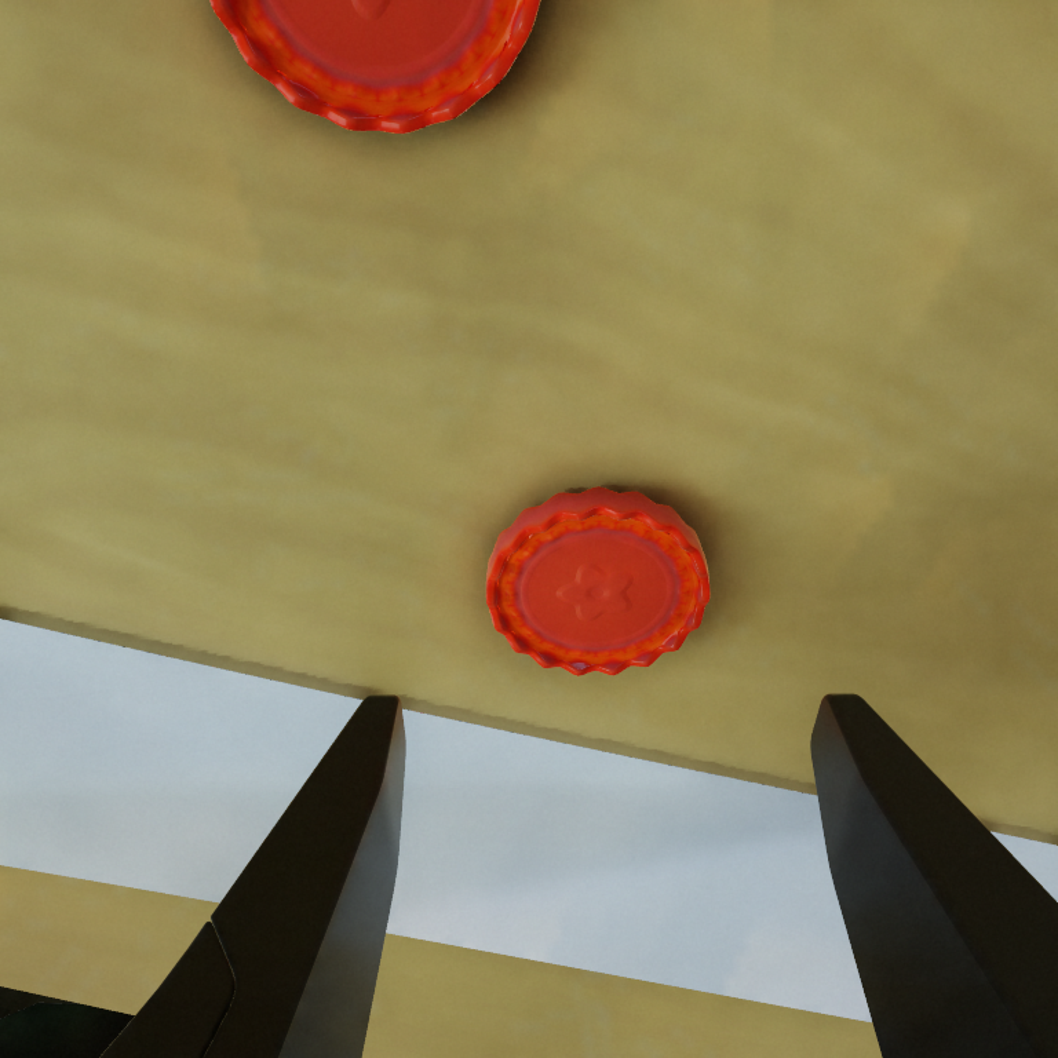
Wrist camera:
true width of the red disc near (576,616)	3.1 centimetres
